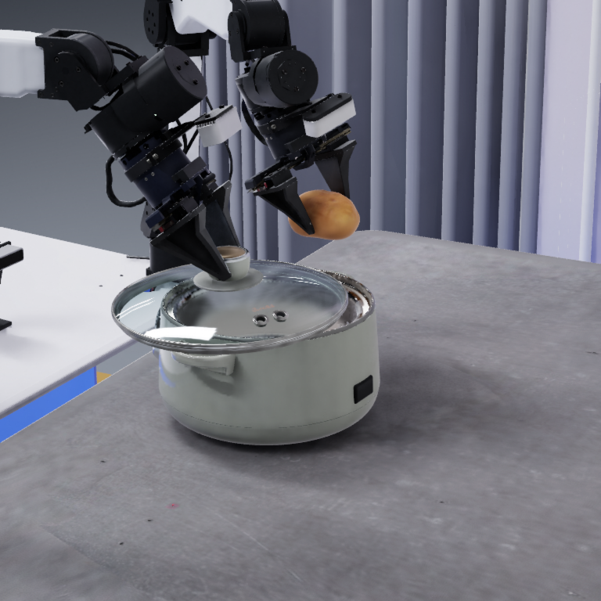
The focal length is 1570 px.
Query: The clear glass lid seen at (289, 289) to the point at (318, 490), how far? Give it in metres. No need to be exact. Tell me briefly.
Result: Just about 0.2 meters.
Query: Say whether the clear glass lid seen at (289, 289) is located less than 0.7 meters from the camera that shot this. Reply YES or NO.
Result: NO
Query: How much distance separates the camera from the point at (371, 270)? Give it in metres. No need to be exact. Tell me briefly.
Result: 2.3 meters from the camera.
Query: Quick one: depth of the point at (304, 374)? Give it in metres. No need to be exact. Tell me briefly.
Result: About 1.7 meters from the camera.
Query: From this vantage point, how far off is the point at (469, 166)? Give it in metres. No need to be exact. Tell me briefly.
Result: Somewhere near 3.1 meters.
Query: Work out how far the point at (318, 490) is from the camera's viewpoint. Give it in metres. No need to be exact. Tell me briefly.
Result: Somewhere near 1.6 meters.
